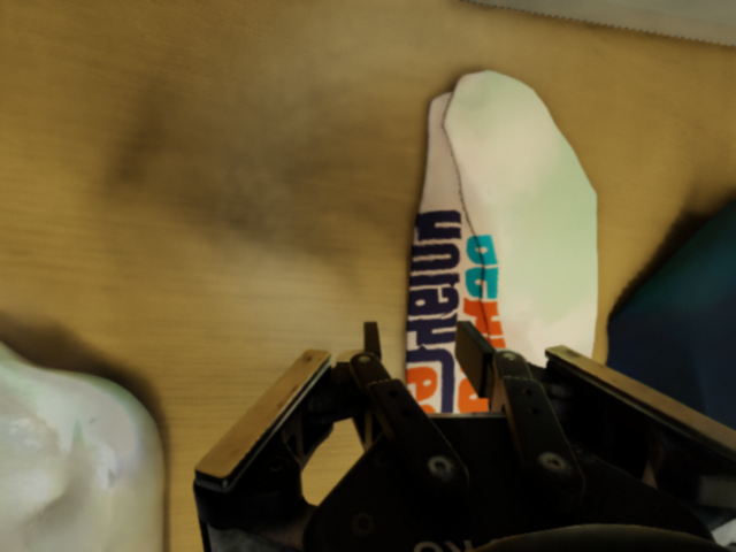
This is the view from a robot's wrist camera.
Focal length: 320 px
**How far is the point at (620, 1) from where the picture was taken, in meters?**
0.190 meters

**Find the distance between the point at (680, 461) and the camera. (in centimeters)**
7.6 centimeters

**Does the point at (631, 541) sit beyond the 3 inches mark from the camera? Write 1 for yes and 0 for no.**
0

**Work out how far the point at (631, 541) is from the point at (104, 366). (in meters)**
0.254 meters

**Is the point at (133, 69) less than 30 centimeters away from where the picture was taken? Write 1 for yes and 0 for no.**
1

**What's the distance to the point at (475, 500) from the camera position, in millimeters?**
70 millimeters

